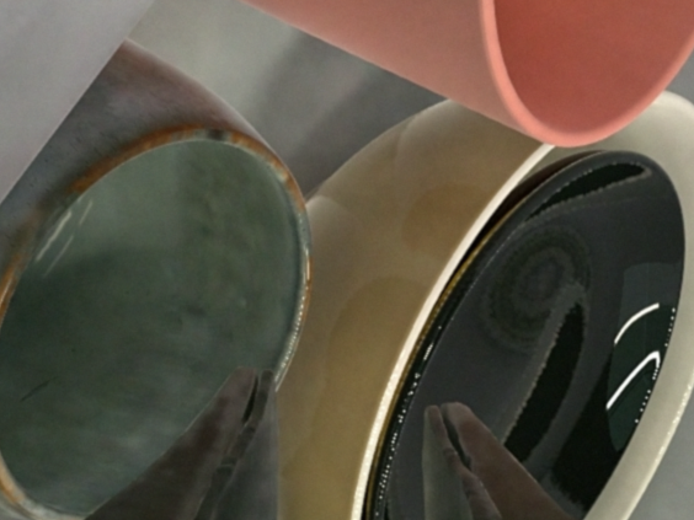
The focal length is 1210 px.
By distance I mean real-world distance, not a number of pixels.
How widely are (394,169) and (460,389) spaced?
71 millimetres

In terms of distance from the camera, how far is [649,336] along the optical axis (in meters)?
0.406

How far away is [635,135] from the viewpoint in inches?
14.86

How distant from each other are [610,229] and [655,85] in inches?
5.57

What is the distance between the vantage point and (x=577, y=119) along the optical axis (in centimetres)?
22.6

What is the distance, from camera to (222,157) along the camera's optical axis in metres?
0.256

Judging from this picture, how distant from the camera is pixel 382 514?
0.991 ft

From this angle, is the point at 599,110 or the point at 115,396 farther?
the point at 115,396

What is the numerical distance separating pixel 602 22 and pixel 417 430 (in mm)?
132

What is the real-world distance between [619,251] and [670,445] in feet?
0.384

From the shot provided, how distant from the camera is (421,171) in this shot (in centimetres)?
29.9

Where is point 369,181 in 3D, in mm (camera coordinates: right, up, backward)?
(6, 20, -311)

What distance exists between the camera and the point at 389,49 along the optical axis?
0.213 metres

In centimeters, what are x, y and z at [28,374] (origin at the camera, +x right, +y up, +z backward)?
(-7.5, -2.7, -28.0)

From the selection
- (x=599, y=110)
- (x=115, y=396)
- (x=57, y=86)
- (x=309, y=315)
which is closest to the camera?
(x=57, y=86)

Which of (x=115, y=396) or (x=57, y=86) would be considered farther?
(x=115, y=396)

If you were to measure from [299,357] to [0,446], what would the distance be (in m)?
0.077

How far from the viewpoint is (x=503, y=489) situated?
4.44 inches

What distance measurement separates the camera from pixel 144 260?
28.7 centimetres

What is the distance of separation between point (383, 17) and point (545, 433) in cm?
22.5

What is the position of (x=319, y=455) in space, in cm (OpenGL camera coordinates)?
(-0.7, -4.7, -29.1)

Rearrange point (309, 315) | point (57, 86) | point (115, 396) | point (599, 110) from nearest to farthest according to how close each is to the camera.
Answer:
point (57, 86)
point (599, 110)
point (115, 396)
point (309, 315)
